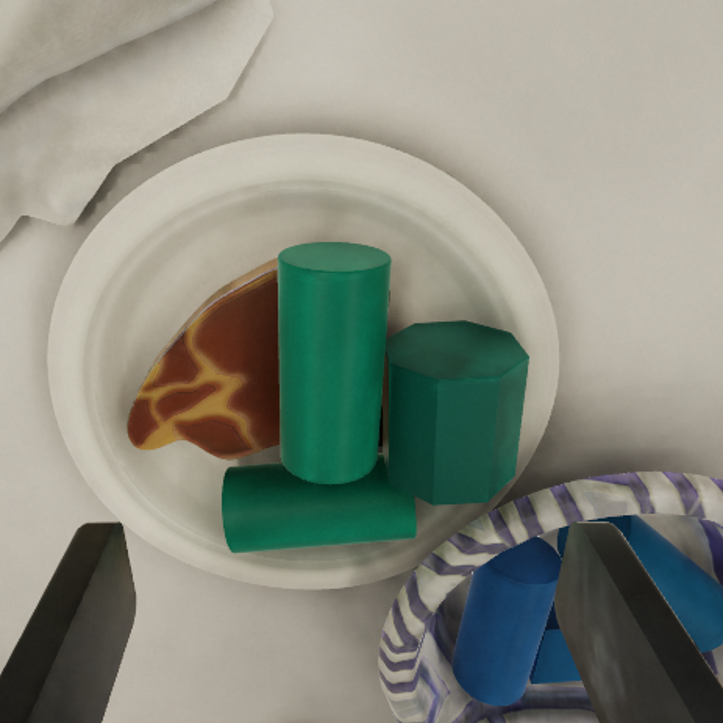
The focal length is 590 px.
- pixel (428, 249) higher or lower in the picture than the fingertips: higher
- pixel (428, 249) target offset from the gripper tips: 1.0 inches right, 1.3 inches up, 3.1 inches forward
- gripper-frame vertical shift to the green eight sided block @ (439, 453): 0.6 inches down
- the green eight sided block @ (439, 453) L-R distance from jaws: 1.1 inches right
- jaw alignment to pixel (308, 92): 0.3 inches left, 2.8 inches up
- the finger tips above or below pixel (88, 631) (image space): above
